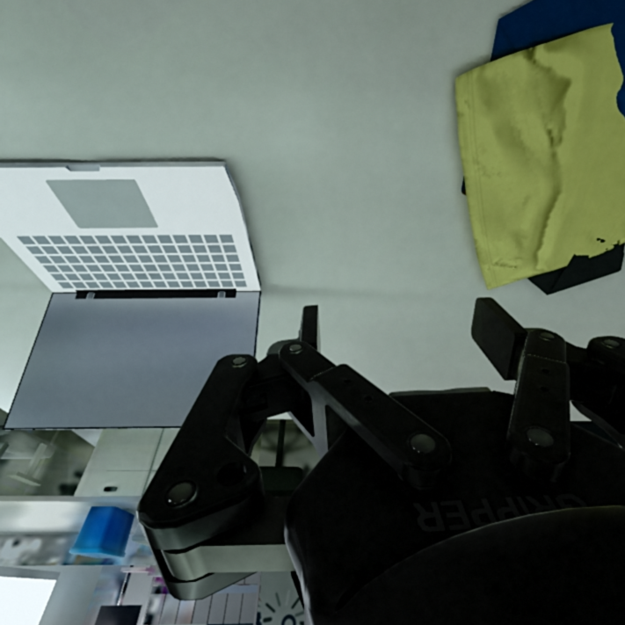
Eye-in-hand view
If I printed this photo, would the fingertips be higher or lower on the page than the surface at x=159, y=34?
The fingertips are lower in the photo.
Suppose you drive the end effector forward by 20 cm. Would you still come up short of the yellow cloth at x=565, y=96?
Yep.
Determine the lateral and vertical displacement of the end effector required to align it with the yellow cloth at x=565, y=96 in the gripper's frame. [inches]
Shift 9.8 in to the right and 5.2 in up.
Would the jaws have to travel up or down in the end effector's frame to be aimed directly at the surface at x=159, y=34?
In the gripper's own frame, the vertical direction toward the surface at x=159, y=34 is up.
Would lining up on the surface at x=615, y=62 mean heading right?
Yep.
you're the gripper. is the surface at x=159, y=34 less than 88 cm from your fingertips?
Yep.
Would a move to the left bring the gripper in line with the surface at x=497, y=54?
Nope.
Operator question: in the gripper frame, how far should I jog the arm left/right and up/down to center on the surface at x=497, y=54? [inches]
The sideways and vertical offset from the gripper's axis to the surface at x=497, y=54 is 6.3 in to the right and 6.6 in up.
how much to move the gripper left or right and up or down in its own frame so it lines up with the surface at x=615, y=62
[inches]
To center the surface at x=615, y=62 on the tool axis, the gripper moves 11.4 in to the right and 6.4 in up.
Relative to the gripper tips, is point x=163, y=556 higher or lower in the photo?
In the photo, point x=163, y=556 appears lower than the gripper tips.
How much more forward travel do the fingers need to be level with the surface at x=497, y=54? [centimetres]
29.5 cm more.
